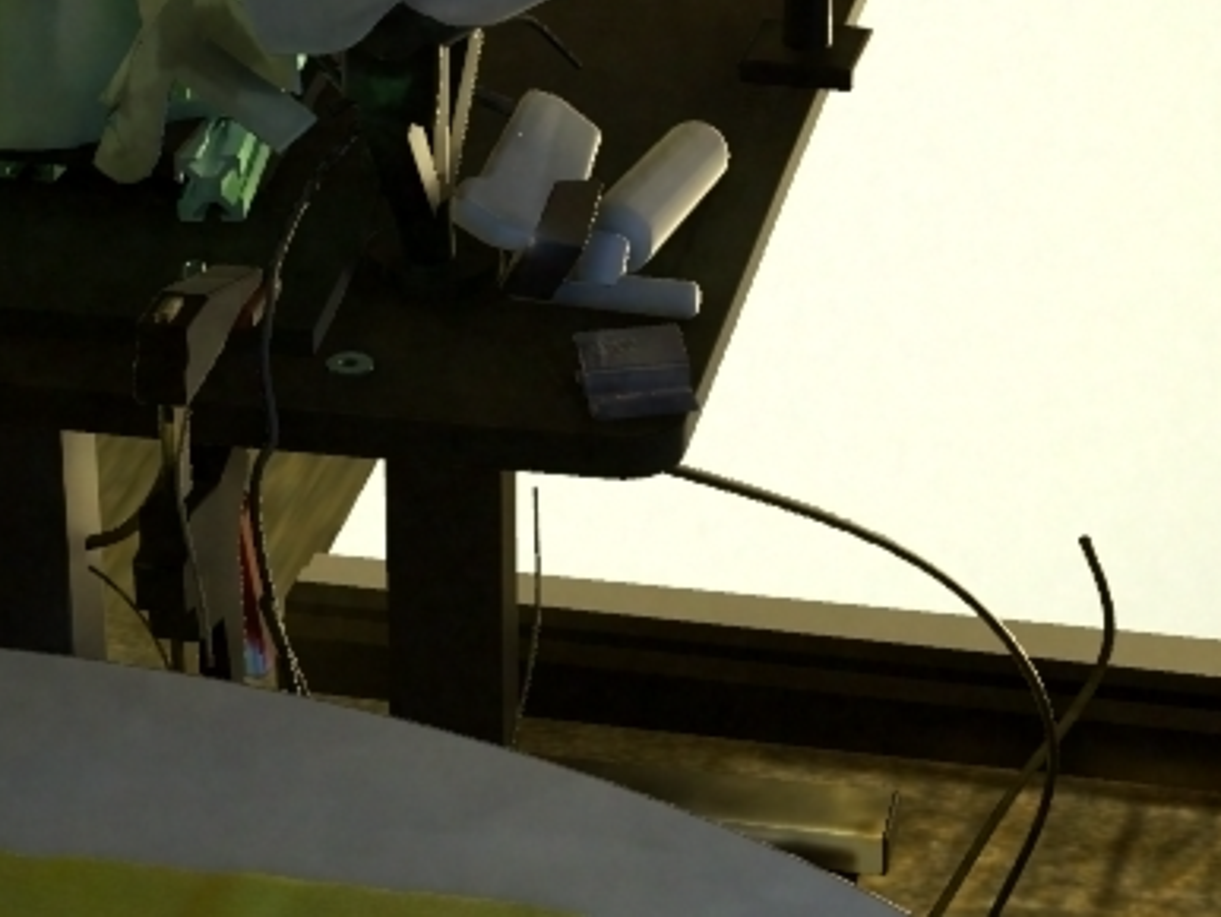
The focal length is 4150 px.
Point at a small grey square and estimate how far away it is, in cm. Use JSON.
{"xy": [618, 371], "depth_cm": 166.4}
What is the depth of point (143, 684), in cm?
163.4
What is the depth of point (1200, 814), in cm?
286.2
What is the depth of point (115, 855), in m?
1.521
